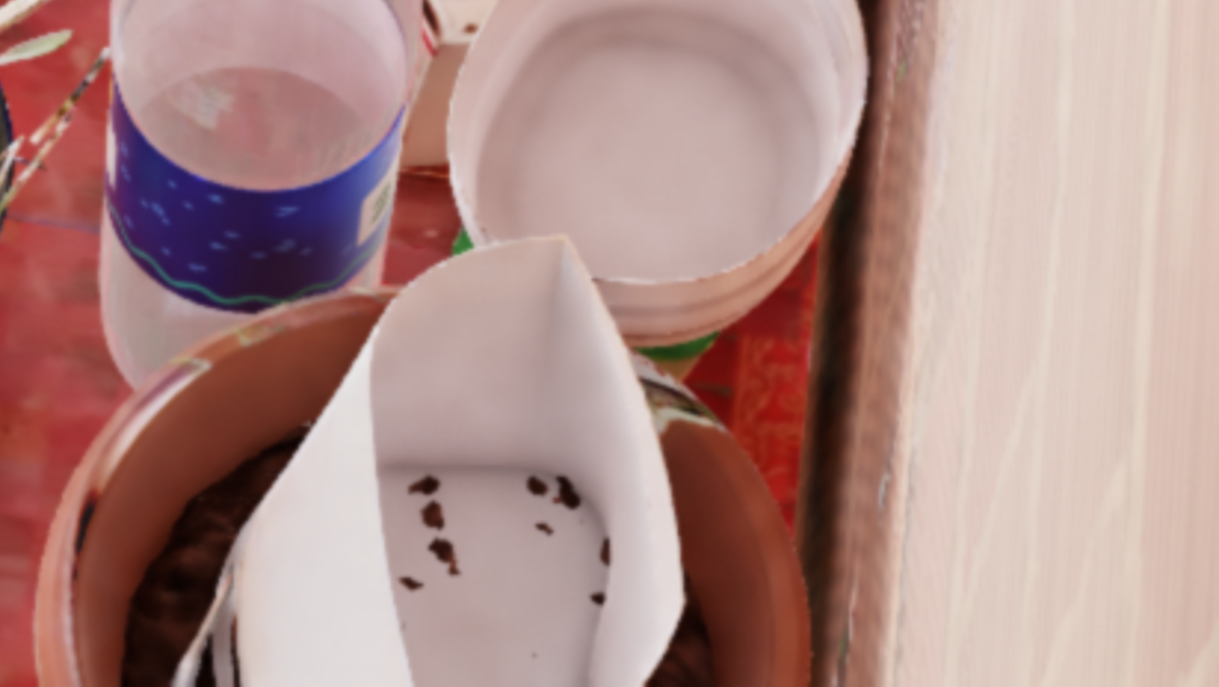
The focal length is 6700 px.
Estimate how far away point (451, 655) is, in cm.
211.2
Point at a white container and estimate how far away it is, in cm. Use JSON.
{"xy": [510, 333], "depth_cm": 211.0}
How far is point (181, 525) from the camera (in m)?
2.136
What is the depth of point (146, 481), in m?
2.116
